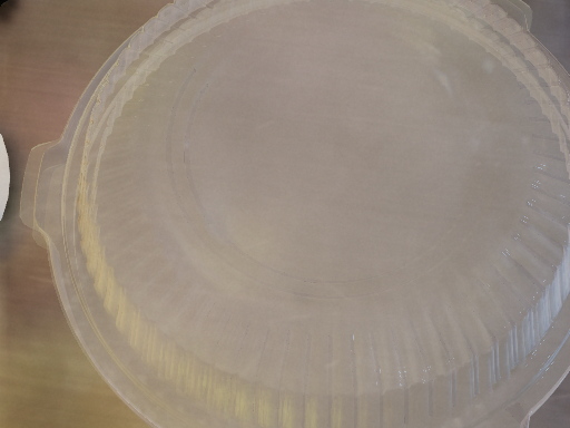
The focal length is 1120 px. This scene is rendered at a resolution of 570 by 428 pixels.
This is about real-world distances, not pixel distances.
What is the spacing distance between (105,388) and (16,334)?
0.152 ft

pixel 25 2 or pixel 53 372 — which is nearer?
pixel 53 372

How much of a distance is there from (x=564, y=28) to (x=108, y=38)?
21.9cm

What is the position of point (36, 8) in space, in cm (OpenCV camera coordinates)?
(-12.2, -10.0, 54.9)

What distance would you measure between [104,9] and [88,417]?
0.201m

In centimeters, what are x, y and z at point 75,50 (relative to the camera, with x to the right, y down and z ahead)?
(-10.1, -7.8, 53.9)

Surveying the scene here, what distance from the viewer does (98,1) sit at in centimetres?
55.0

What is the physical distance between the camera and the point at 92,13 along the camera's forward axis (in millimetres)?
547

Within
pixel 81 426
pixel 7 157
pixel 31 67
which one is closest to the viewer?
pixel 81 426

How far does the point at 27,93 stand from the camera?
53.0 cm

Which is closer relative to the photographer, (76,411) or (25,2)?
(76,411)

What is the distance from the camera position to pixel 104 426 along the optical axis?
0.466 meters

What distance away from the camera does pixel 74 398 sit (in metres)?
0.471

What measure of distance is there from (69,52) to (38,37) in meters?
0.018

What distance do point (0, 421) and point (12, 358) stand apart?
27 mm

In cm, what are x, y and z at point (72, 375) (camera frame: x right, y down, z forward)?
(-9.0, 6.8, 47.5)

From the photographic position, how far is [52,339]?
1.579ft

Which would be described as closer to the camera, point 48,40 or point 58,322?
point 58,322

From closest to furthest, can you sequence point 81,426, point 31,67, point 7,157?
point 81,426, point 7,157, point 31,67

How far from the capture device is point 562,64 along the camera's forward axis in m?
0.530

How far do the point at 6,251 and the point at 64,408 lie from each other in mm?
77

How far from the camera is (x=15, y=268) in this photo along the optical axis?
49.5cm

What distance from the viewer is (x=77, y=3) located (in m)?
0.550
